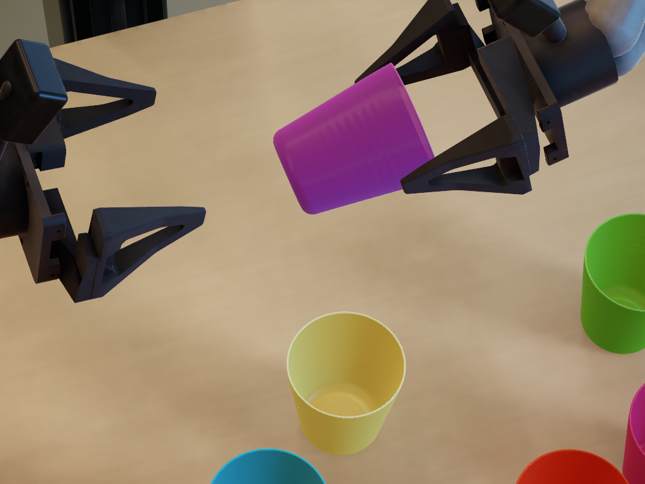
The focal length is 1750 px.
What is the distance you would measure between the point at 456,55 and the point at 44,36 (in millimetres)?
1273

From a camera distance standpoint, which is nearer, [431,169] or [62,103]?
[62,103]

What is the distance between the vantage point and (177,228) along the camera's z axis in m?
1.030

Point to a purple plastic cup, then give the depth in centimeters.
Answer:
[339, 157], 104.4 centimeters

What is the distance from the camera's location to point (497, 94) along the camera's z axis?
1046 mm

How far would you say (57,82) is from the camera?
0.938m

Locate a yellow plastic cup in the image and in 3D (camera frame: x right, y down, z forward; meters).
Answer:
(337, 418), at (0.009, 0.112, 1.112)

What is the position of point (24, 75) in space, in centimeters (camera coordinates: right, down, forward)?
(-15.8, -8.8, 93.1)

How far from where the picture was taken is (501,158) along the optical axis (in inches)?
41.17

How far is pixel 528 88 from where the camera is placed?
1033 millimetres

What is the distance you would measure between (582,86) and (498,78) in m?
0.055

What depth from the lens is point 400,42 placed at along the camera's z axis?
107.7 cm

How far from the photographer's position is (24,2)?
7.600ft

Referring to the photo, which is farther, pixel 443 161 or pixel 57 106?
pixel 443 161

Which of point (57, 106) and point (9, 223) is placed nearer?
point (57, 106)

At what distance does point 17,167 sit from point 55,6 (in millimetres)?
663

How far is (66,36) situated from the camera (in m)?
1.632

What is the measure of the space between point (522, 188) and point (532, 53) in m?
0.082

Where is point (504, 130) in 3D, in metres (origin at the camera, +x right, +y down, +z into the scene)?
(0.106, -0.065, 1.022)
